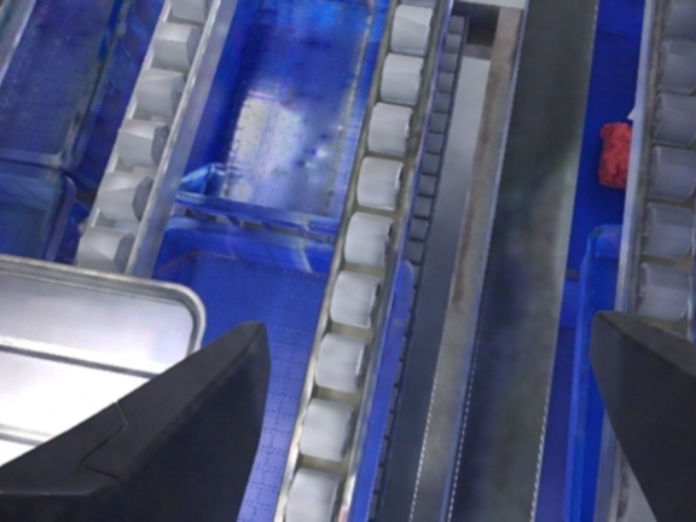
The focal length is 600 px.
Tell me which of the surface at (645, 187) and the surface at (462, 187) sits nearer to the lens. The surface at (645, 187)
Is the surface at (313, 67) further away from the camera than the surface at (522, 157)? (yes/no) Yes
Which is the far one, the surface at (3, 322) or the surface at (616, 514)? The surface at (3, 322)
